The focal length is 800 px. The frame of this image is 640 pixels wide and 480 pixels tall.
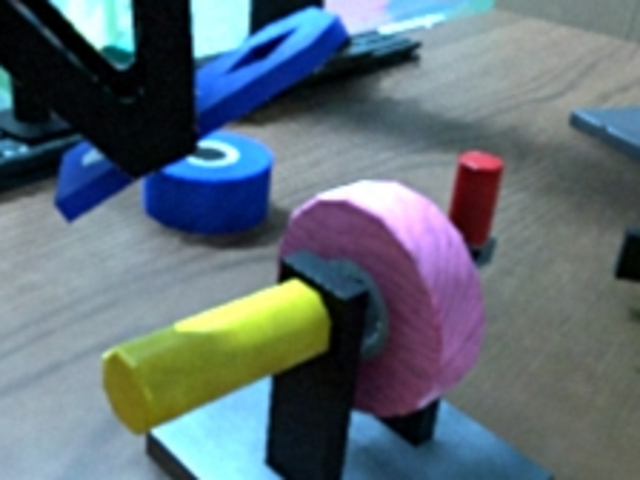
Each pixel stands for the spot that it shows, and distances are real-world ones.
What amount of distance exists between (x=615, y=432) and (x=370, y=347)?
5.71 inches

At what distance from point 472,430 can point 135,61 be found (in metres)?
0.185

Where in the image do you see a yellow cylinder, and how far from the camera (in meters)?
[155,395], 0.191 meters

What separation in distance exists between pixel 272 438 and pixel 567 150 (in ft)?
1.492

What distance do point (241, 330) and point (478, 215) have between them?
0.324ft

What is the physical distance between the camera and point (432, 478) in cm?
27.6

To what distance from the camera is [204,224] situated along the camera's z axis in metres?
0.446

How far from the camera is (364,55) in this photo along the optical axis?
2.424 ft

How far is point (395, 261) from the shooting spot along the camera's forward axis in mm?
229

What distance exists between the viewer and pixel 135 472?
0.945 ft

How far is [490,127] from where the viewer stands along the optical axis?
2.207ft

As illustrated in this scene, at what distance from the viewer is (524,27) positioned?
3.496 ft

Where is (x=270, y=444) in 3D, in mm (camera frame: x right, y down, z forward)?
(-16, 69, 270)

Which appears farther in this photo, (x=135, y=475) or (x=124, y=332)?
(x=124, y=332)

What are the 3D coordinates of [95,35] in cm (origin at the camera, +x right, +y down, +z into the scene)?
(-46.9, -43.0, 174.0)

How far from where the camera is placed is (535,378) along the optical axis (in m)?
0.358
